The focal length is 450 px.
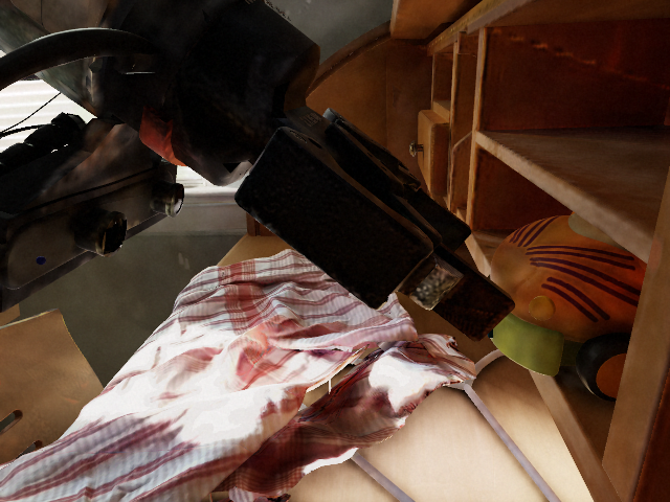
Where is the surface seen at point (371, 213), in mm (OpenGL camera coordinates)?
(10, 11, -131)

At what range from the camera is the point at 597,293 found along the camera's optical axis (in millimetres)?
177

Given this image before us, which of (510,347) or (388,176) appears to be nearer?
(388,176)

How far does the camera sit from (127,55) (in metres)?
0.139

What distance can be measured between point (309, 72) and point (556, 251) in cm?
13.0

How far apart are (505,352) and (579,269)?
0.168 ft

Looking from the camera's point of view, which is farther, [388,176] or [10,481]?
[10,481]

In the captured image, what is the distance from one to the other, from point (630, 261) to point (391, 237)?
0.369 feet

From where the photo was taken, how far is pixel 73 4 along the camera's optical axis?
0.460 ft

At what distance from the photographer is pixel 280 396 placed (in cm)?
35.6

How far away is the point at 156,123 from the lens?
0.166m

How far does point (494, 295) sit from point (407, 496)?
223 mm

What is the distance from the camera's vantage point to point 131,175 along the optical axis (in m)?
0.218

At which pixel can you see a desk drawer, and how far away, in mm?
(436, 149), 510 mm

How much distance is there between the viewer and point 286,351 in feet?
1.624

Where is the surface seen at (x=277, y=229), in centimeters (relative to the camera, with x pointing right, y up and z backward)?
(-1.7, 0.6, -13.7)

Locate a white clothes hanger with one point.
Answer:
[539,480]

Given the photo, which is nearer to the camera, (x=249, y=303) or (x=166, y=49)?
(x=166, y=49)

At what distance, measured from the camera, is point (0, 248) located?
0.146 meters
